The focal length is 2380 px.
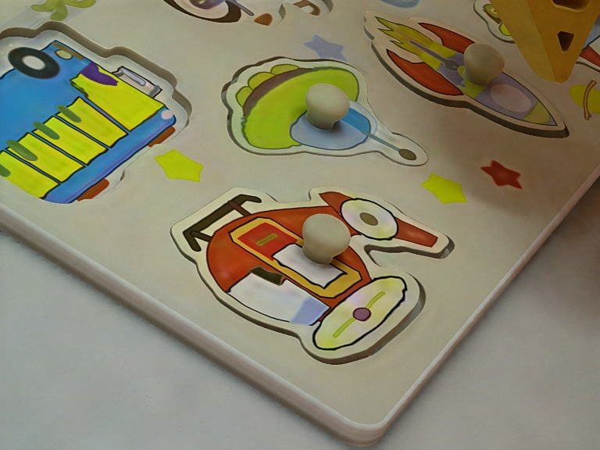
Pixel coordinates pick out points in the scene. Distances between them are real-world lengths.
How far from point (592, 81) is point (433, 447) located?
0.20 meters

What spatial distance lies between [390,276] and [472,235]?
0.132 feet

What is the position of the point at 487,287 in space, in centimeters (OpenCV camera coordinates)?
(4.9, 1.6, 62.1)

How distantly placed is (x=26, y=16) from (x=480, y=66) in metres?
0.14

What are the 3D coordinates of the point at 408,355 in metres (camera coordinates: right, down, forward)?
(0.027, 0.032, 0.583)

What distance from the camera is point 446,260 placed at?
2.047ft

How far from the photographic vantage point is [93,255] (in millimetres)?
569

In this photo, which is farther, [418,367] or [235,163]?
[235,163]

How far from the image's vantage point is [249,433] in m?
0.55

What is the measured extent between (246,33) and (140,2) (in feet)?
0.10

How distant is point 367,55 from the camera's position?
2.284 ft

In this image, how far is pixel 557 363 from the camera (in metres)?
0.62

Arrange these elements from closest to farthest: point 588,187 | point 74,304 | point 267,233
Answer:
point 74,304, point 267,233, point 588,187

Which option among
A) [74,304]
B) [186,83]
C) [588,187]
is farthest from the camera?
[588,187]

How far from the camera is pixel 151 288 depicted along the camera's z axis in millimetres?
567

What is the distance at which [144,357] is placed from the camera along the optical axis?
556 mm

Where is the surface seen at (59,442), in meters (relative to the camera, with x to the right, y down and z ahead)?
(-0.053, 0.048, 0.522)

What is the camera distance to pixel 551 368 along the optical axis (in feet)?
2.01

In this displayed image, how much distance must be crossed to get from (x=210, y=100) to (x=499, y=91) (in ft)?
0.34

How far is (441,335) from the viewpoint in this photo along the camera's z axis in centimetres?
59.6

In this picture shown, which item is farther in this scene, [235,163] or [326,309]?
[235,163]

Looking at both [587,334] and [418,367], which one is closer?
[418,367]

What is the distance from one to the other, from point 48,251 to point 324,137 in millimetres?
107
